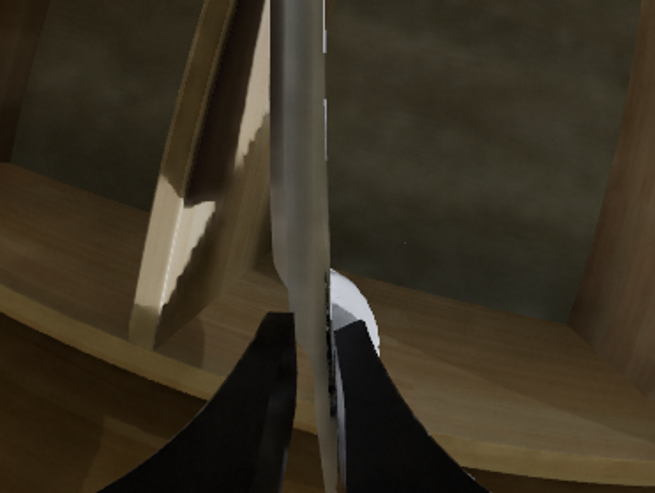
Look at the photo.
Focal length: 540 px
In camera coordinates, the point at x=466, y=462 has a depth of 25.4 centimetres.
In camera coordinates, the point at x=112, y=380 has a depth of 34.0 centimetres.
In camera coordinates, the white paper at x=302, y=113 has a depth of 18.2 centimetres.
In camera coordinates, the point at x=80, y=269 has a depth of 33.3 centimetres.
